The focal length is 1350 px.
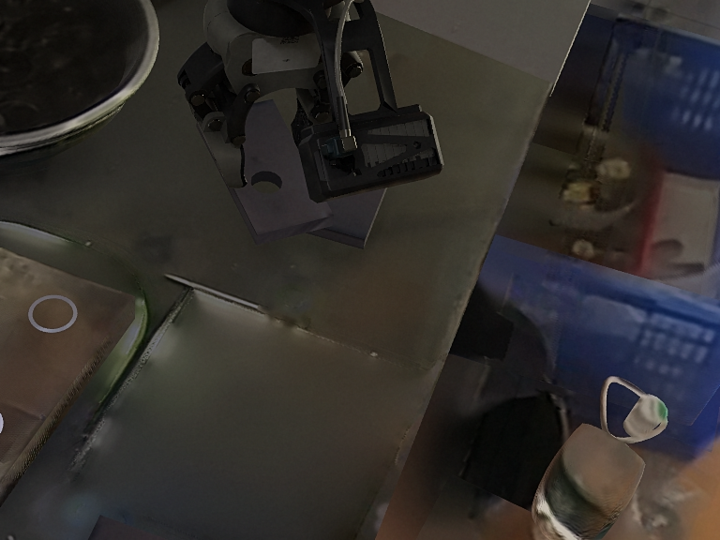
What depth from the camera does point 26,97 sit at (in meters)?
0.817

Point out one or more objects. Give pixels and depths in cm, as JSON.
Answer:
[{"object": "thin washer", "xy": [75, 309], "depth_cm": 74.3}]

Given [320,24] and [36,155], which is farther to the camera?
[36,155]

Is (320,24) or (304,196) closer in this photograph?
(320,24)

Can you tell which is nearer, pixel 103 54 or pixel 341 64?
pixel 341 64

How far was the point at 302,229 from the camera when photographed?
786mm

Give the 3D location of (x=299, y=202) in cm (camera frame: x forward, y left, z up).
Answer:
(79.3, 3.6, 4.0)

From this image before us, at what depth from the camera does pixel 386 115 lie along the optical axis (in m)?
0.683

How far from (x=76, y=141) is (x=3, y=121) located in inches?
1.73

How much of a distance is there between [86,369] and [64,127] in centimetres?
14.8

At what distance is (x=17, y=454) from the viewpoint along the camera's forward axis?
68.0 cm

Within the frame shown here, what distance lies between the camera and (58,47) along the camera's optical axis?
850 millimetres

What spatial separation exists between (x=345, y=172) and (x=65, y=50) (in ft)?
0.881

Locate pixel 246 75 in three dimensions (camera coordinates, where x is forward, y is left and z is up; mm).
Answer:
(728, 62, 105)

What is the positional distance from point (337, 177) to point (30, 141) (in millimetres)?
205

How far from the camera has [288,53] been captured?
0.727 metres

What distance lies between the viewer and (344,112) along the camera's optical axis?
0.647 meters

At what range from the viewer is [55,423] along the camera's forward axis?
2.337 ft
